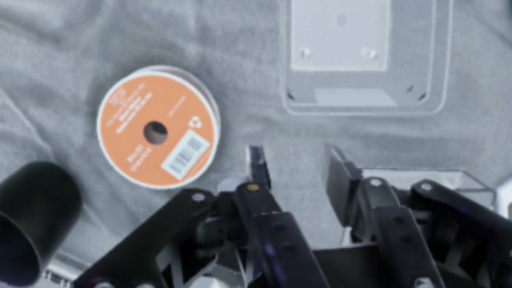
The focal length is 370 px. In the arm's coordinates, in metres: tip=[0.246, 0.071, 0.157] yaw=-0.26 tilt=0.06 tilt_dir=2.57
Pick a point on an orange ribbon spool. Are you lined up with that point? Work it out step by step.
Orange ribbon spool: at (129, 136)
Going straight down, the gripper lands at: (274, 92)
Error right in the image ≈ -0.116 m
Error up in the image ≈ -0.031 m
Image right, in the arm's axes = (cos(yaw), sin(yaw)) = (cos(-0.26), sin(-0.26)) = (0.966, -0.257)
Image up, in the arm's axes = (-sin(yaw), cos(yaw)) = (0.257, 0.966)
Move = error right × image right + error up × image up = -0.116 × (0.966, -0.257) + (-0.031) × (0.257, 0.966) = (-0.120, 0.000) m
Target = tip + move = (0.246, 0.071) + (-0.120, 0.000) = (0.126, 0.071) m
Distance to move = √((-0.120)² + 0.000²) = 0.120 m
Lined up (within 0.02 m)? 0.120 ≥ 0.02, so no
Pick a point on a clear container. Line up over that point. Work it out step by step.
Clear container: at (360, 54)
Going straight down, the gripper lands at: (274, 92)
Error right in the image ≈ 0.062 m
Error up in the image ≈ 0.037 m
Image right, in the arm's axes = (cos(yaw), sin(yaw)) = (cos(-0.26), sin(-0.26)) = (0.966, -0.257)
Image up, in the arm's axes = (-sin(yaw), cos(yaw)) = (0.257, 0.966)
Move = error right × image right + error up × image up = 0.062 × (0.966, -0.257) + 0.037 × (0.257, 0.966) = (0.069, 0.020) m
Target = tip + move = (0.246, 0.071) + (0.069, 0.020) = (0.315, 0.091) m
Distance to move = √(0.069² + 0.020²) = 0.072 m
Lined up before the move (within 0.02 m)? 0.072 ≥ 0.02, so no
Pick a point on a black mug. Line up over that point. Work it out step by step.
Black mug: at (16, 207)
Going straight down, the gripper lands at: (274, 92)
Error right in the image ≈ -0.194 m
Error up in the image ≈ -0.068 m
Image right, in the arm's axes = (cos(yaw), sin(yaw)) = (cos(-0.26), sin(-0.26)) = (0.966, -0.257)
Image up, in the arm's axes = (-sin(yaw), cos(yaw)) = (0.257, 0.966)
Move = error right × image right + error up × image up = -0.194 × (0.966, -0.257) + (-0.068) × (0.257, 0.966) = (-0.205, -0.016) m
Target = tip + move = (0.246, 0.071) + (-0.205, -0.016) = (0.041, 0.055) m
Distance to move = √((-0.205)² + (-0.016)²) = 0.206 m
Lined up before the move (within 0.02 m)? 0.206 ≥ 0.02, so no
